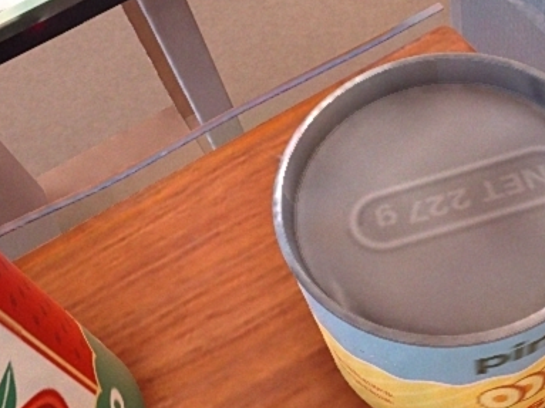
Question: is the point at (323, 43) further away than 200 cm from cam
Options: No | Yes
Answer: No

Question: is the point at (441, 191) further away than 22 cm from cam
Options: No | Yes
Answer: No

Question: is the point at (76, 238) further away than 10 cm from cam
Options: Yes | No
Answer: Yes

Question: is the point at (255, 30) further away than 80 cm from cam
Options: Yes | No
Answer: Yes

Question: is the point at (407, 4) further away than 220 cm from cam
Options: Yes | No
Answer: No

